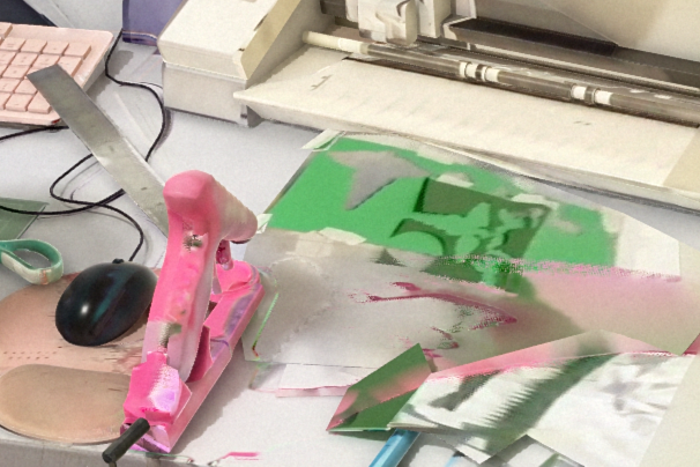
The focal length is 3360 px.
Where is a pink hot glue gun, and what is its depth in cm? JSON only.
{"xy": [188, 281], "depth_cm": 219.9}
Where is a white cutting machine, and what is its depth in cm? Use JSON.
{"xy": [515, 87], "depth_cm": 254.9}
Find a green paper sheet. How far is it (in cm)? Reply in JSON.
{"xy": [424, 264], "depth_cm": 234.6}
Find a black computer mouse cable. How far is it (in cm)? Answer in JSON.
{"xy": [51, 213], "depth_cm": 247.1}
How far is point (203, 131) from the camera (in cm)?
258.7
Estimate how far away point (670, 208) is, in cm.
243.5
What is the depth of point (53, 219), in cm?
247.2
